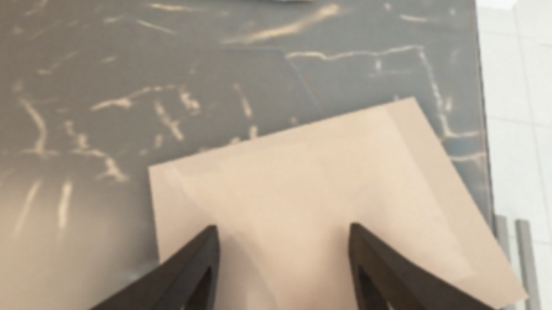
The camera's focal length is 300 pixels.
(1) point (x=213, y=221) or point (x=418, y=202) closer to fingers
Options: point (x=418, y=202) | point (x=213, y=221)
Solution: point (x=213, y=221)
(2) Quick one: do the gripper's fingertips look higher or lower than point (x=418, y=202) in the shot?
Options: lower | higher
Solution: lower
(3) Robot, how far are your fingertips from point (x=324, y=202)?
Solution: 0.9 inches
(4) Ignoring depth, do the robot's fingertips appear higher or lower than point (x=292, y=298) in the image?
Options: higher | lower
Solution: higher
